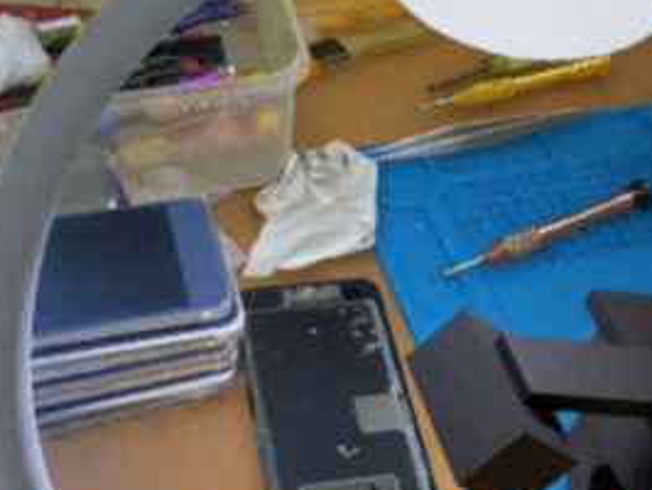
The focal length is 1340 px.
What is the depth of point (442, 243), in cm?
61.5
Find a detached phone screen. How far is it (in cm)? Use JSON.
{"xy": [317, 346], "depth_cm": 56.1}
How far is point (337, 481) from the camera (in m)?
0.509
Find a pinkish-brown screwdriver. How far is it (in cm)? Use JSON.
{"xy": [560, 226], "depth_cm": 61.5}
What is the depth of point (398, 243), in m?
0.617
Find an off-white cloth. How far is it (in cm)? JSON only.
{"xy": [322, 202], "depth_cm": 62.3}
